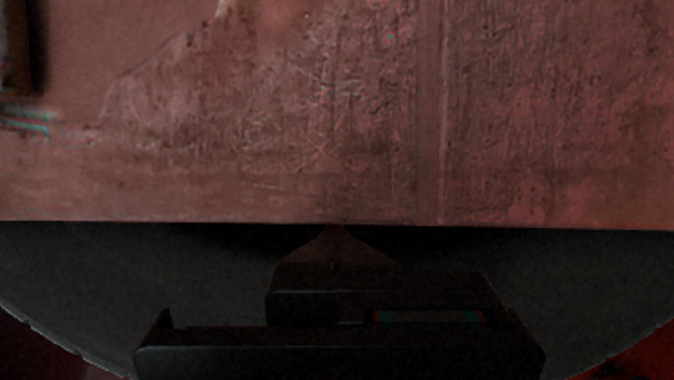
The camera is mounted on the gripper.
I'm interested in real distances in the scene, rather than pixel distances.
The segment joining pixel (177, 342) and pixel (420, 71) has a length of 14.0 centimetres.
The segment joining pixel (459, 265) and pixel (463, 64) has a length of 11.0 centimetres.
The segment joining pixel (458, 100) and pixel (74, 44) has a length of 18.0 centimetres.
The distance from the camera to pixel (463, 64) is 15.4 centimetres.
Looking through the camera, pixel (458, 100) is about 15.7 centimetres away.
